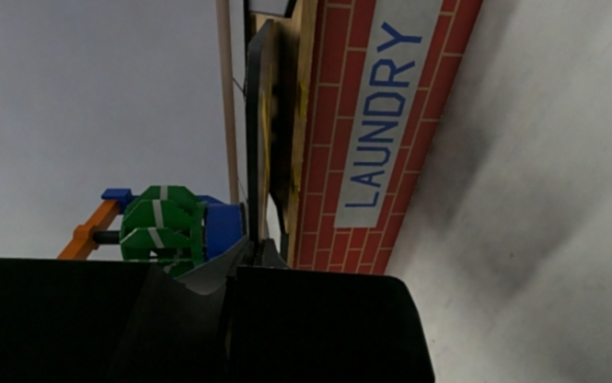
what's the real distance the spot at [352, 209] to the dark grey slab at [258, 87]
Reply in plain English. That's roughly 16.3 cm.
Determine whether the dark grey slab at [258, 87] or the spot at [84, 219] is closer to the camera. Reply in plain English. Pretty sure it's the dark grey slab at [258, 87].
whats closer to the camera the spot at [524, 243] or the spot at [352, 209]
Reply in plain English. The spot at [524, 243] sits closer.
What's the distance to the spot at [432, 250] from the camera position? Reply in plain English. The depth is 21.8 cm.
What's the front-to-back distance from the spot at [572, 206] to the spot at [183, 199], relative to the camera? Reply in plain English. Around 13.7 cm deeper.
